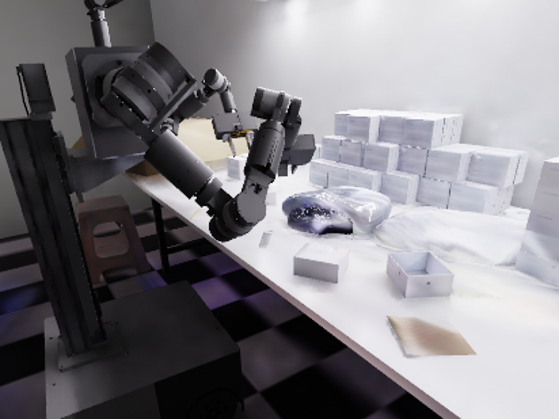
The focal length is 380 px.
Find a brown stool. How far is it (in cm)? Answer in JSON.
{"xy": [105, 206], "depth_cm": 228.2}
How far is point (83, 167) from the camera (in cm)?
100.1
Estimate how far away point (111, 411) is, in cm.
106.6
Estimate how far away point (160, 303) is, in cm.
149.1
